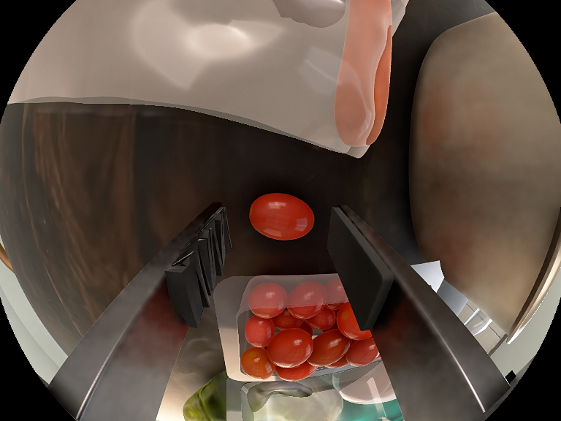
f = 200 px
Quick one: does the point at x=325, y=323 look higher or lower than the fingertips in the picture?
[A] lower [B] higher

A

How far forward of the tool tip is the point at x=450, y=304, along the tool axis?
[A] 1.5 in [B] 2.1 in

B

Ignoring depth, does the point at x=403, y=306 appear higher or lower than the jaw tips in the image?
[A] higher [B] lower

B

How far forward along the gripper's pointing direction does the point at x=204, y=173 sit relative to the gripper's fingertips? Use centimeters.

2.2 cm

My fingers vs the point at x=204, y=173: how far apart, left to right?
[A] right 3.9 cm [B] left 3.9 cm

B

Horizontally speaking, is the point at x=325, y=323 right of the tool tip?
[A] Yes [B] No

A

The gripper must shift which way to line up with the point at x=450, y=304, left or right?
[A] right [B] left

A

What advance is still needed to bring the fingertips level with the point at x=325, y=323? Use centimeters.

0.7 cm

